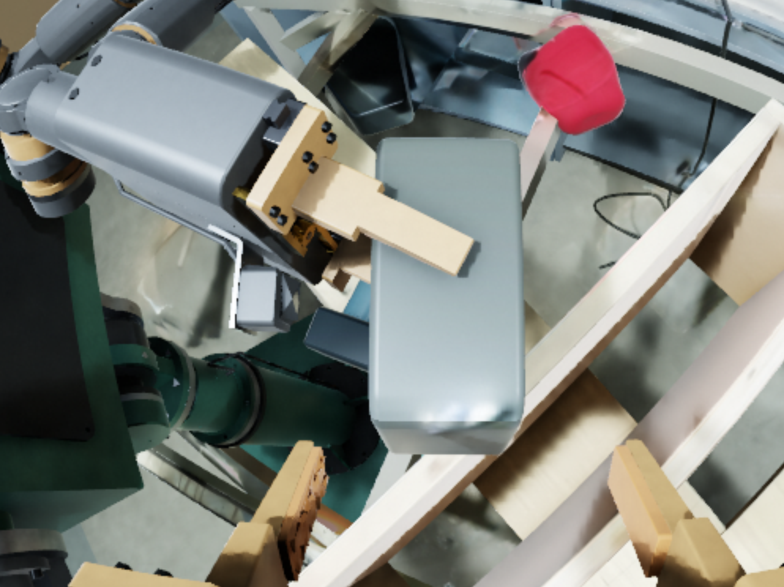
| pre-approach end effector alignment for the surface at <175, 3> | Left 221 millimetres, up 212 millimetres |
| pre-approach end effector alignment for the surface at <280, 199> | Left 58 millimetres, up 60 millimetres |
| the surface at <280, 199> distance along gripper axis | 54 millimetres |
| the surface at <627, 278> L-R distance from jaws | Right 104 millimetres |
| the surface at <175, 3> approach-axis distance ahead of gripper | 291 millimetres |
